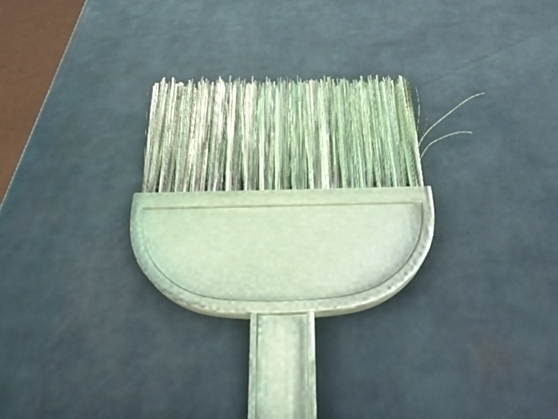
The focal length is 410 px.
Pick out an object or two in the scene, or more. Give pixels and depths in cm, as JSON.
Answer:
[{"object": "broom", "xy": [341, 265], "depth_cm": 14.8}]

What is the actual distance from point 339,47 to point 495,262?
13.5 cm

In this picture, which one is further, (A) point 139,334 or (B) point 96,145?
(B) point 96,145

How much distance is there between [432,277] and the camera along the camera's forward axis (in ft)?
0.49

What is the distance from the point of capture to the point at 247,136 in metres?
0.18

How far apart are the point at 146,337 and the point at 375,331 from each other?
3.20 inches

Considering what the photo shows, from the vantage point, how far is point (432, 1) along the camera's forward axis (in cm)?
23.7

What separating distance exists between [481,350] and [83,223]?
0.16 metres

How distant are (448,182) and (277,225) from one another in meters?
0.08

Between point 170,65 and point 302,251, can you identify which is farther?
point 170,65

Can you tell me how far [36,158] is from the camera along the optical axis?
0.632 ft

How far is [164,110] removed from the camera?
0.20 m

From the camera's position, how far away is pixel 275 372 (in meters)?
0.13

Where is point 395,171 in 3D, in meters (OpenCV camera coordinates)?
(0.048, -0.016, 0.169)

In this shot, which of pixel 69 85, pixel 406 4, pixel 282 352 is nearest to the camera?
pixel 282 352

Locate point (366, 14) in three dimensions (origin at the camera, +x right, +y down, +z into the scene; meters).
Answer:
(0.049, -0.107, 0.234)

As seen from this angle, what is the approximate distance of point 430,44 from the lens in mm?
218

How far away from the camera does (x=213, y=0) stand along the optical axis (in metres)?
0.25
